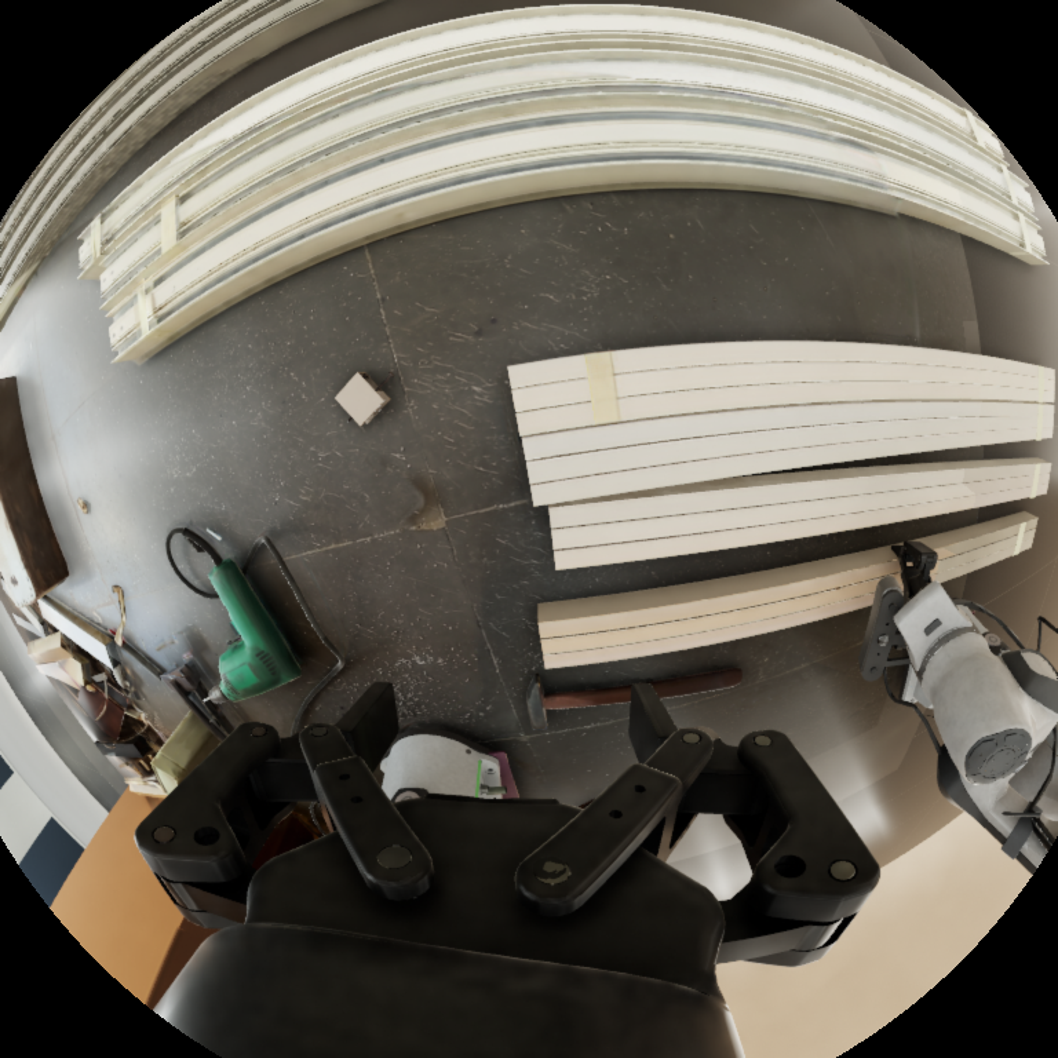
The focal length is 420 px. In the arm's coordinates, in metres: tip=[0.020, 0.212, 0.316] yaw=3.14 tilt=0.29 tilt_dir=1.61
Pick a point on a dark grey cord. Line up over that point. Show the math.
Dark grey cord: at (280, 562)
Going straight down, the gripper lands at: (526, 489)
Gap right in the image: about -0.259 m
Gap up in the image: about -0.049 m
Image right, in the arm's axes = (cos(yaw), sin(yaw)) = (cos(3.14), sin(3.14)) = (-1.000, 0.002)
Image up, in the arm's axes = (-sin(yaw), cos(yaw)) = (-0.002, -1.000)
Move = gap right * image right + gap up * image up = -0.259 * (-1.000, 0.002) + (-0.049) * (-0.002, -1.000) = (0.259, 0.048) m
New position = tip + move = (0.020, 0.212) + (0.259, 0.048) = (0.279, 0.260) m
Distance to move = sqrt(0.259^2 + 0.048^2) = 0.263 m
Lined up before the move (within 0.02 m)? 0.263 >= 0.02, so no
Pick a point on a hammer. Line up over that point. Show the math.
Hammer: at (604, 697)
Going straight down, the gripper lands at: (526, 489)
Gap right in the image: about 0.091 m
Gap up in the image: about -0.268 m
Image right, in the arm's axes = (cos(yaw), sin(yaw)) = (cos(3.14), sin(3.14)) = (-1.000, 0.002)
Image up, in the arm's axes = (-sin(yaw), cos(yaw)) = (-0.002, -1.000)
Move = gap right * image right + gap up * image up = 0.091 * (-1.000, 0.002) + (-0.268) * (-0.002, -1.000) = (-0.090, 0.268) m
New position = tip + move = (0.020, 0.212) + (-0.090, 0.268) = (-0.070, 0.480) m
Distance to move = sqrt((-0.090)^2 + 0.268^2) = 0.283 m
Lined up before the move (within 0.02 m)? 0.283 >= 0.02, so no
